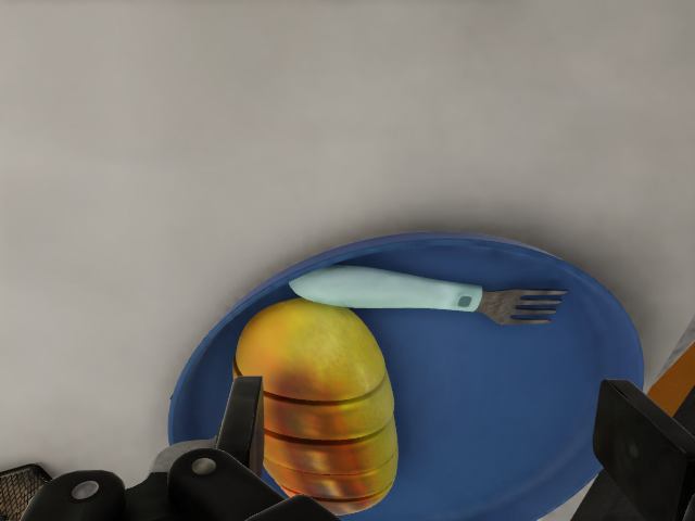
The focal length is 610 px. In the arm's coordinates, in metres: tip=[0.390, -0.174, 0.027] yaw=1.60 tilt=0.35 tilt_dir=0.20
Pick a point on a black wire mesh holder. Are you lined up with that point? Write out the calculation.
Black wire mesh holder: pixel (35, 467)
Where the gripper would land: (370, 188)
Error right in the picture: about -0.177 m
Error up in the picture: about -0.171 m
Picture right, in the arm's axes = (cos(yaw), sin(yaw)) = (cos(1.60), sin(1.60)) = (-0.029, 1.000)
Picture up, in the arm's axes = (-sin(yaw), cos(yaw)) = (-1.000, -0.029)
Move = error right * picture right + error up * picture up = -0.177 * (-0.029, 1.000) + (-0.171) * (-1.000, -0.029) = (0.176, -0.172) m
New position = tip + move = (0.390, -0.174) + (0.176, -0.172) = (0.566, -0.346) m
Distance to move = sqrt(0.176^2 + (-0.172)^2) = 0.246 m
Lined up (within 0.02 m)? 0.246 >= 0.02, so no
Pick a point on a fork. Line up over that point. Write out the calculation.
Fork: pixel (395, 290)
Where the gripper would land: (370, 188)
Error right in the picture: about 0.014 m
Error up in the picture: about -0.046 m
Picture right, in the arm's axes = (cos(yaw), sin(yaw)) = (cos(1.60), sin(1.60)) = (-0.029, 1.000)
Picture up, in the arm's axes = (-sin(yaw), cos(yaw)) = (-1.000, -0.029)
Move = error right * picture right + error up * picture up = 0.014 * (-0.029, 1.000) + (-0.046) * (-1.000, -0.029) = (0.046, 0.015) m
New position = tip + move = (0.390, -0.174) + (0.046, 0.015) = (0.436, -0.159) m
Distance to move = sqrt(0.046^2 + 0.015^2) = 0.048 m
Lined up to begin with (within 0.02 m)? 0.048 >= 0.02, so no
